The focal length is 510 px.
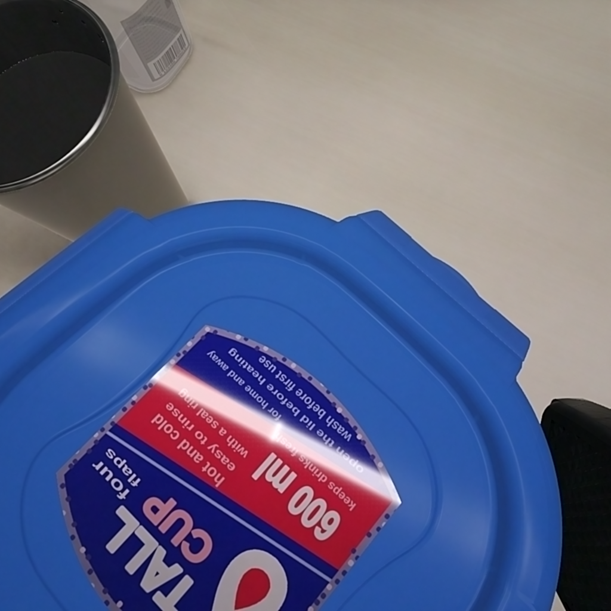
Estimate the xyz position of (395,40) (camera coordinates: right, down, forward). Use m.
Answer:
(0.063, -0.185, 0.358)

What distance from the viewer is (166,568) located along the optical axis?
6.4cm

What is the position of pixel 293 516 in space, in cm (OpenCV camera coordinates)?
(-0.2, 2.7, 6.6)

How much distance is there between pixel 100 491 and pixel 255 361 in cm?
2.6

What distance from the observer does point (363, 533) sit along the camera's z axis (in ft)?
0.22

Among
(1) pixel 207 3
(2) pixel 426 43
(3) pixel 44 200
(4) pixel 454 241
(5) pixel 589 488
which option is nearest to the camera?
(5) pixel 589 488

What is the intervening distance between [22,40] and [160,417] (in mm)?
233

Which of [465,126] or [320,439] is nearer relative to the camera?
[320,439]

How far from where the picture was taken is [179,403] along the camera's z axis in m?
0.07

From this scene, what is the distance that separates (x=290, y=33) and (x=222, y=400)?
36.3 cm

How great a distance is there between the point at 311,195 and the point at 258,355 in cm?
27.4

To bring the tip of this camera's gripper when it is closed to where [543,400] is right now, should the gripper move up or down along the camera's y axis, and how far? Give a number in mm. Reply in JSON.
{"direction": "down", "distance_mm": 31}

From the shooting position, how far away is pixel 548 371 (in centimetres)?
29.5

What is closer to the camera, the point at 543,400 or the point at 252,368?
the point at 252,368

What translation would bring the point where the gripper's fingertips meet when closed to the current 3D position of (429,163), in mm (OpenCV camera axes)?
(91, -115, 255)

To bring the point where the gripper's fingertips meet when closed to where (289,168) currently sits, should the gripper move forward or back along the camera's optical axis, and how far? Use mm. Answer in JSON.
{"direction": "forward", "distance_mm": 264}

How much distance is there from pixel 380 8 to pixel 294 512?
1.269 feet

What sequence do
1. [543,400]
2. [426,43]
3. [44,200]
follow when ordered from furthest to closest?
[426,43] → [543,400] → [44,200]

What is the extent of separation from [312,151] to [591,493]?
1.016ft

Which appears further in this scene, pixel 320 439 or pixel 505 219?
pixel 505 219

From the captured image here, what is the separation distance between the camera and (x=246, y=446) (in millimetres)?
69

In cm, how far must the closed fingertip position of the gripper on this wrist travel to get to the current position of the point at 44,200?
17.5

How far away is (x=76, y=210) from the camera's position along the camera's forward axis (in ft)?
0.73

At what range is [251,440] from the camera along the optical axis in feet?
0.23

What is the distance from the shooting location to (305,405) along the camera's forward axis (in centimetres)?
7.1

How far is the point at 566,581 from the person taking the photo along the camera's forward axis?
0.225 ft

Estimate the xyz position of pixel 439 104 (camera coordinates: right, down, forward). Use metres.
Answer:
(0.090, -0.135, 0.343)
